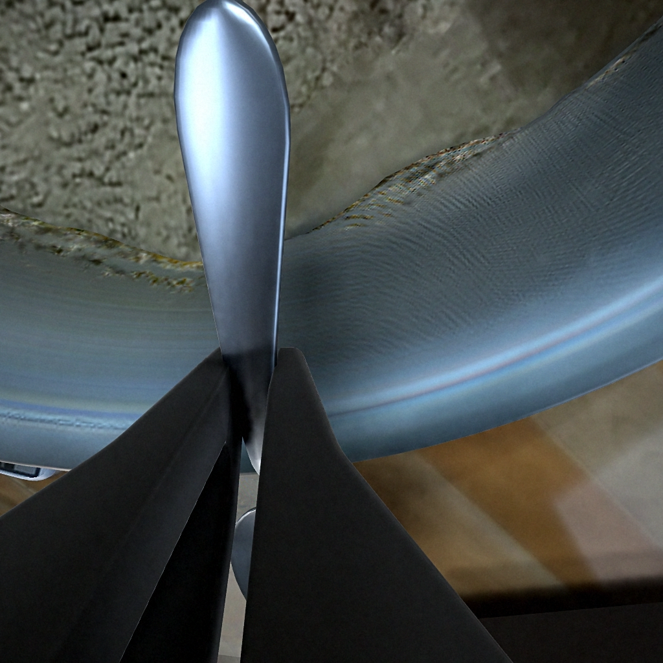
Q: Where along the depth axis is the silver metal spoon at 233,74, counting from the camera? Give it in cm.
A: roughly 6.5 centimetres
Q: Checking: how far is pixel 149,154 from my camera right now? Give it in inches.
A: roughly 8.6 inches
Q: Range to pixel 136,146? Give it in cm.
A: roughly 22.0 centimetres
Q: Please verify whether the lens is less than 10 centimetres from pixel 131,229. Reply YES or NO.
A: NO
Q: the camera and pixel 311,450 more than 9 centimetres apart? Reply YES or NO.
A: NO
